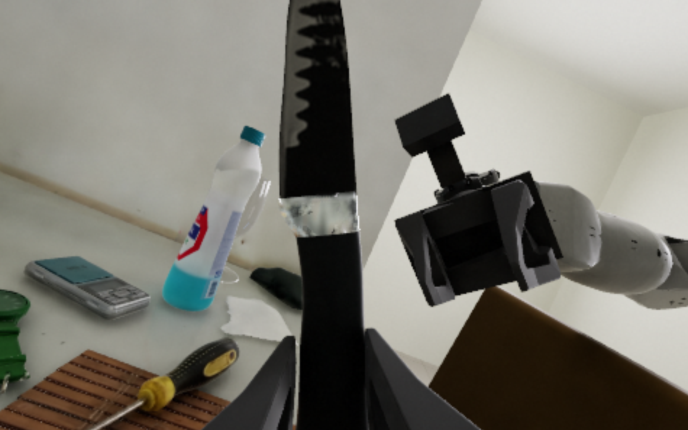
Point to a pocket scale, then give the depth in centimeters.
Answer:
[73,281], 37.0 centimeters

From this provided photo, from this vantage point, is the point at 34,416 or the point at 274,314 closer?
the point at 34,416

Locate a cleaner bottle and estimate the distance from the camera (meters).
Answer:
(204, 267), 0.446 meters

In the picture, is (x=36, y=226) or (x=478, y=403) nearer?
(x=36, y=226)

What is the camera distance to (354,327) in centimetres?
10.3

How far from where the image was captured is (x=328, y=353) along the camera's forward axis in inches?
4.00

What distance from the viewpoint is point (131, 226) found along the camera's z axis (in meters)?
0.683

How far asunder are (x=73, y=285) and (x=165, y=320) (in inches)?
4.07

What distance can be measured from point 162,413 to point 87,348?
10.7cm

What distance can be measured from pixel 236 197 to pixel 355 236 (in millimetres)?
375

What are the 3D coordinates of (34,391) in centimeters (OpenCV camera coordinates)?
(-22.9, 13.0, 24.5)

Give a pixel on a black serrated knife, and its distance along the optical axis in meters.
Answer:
(312, 77), 0.104 meters

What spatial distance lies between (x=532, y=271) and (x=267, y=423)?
6.38 inches

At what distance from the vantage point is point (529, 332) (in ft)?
1.801

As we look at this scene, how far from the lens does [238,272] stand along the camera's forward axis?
68.2 cm

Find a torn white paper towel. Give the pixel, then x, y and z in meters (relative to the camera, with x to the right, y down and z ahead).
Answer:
(248, 312), at (-0.146, 0.147, 0.508)

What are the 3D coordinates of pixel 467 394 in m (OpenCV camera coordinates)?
(0.223, 0.327, 0.610)

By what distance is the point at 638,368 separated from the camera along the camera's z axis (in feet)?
1.248

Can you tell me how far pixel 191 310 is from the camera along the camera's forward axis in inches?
17.72

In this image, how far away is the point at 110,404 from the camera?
0.261m

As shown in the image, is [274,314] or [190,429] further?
[274,314]
